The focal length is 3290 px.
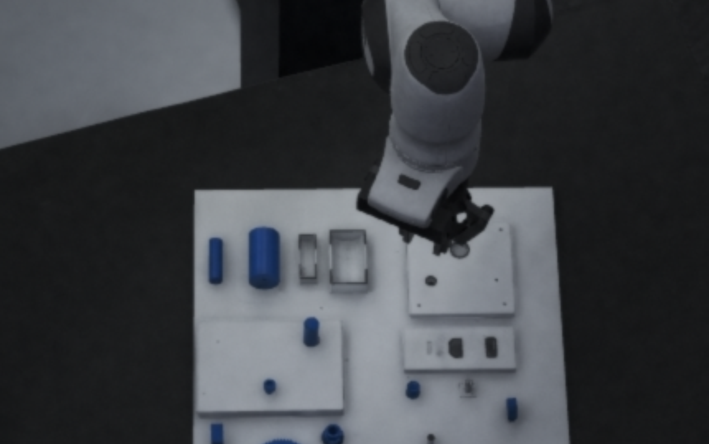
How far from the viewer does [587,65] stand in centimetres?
363.2

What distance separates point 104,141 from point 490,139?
16.49 inches

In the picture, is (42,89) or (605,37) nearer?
(605,37)

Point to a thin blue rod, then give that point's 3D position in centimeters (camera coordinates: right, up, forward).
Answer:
[213,268], at (-14.8, -4.9, 346.5)

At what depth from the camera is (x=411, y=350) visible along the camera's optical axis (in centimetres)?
342.8

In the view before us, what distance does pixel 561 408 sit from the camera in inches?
134.15

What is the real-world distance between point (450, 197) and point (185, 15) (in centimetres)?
114.4

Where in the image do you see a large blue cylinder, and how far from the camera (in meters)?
(259, 266), 3.447 meters

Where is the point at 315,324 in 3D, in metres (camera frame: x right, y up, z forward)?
(-0.040, -0.105, 3.394)

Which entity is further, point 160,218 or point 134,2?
point 134,2

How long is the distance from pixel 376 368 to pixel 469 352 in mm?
98

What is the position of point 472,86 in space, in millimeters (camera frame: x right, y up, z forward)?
(109, 125, 3048)

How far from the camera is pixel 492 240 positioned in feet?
11.47

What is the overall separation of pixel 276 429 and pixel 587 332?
1.143 feet

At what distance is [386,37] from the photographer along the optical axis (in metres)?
3.10

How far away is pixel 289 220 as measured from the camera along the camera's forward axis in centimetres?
351.4

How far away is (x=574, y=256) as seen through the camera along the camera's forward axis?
3.51 m

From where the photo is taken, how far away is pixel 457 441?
3.38 metres
